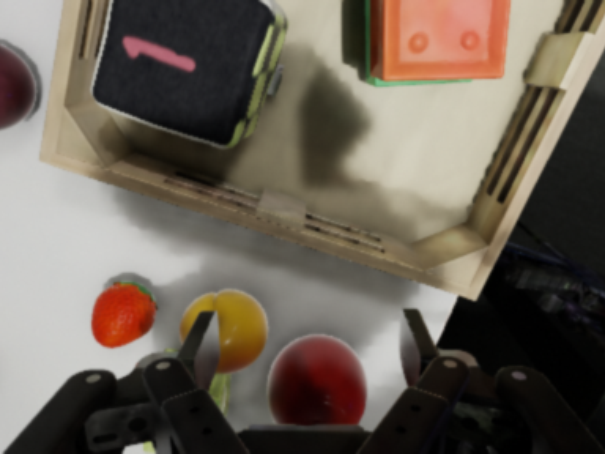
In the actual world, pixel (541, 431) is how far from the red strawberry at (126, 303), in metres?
It's about 0.284 m.
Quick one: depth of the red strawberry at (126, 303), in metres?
I'd say 0.336 m.
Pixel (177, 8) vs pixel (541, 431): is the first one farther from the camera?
yes
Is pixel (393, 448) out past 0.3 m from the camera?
no
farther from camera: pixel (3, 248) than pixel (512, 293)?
no
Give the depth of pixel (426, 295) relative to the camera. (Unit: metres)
0.368 m or so.
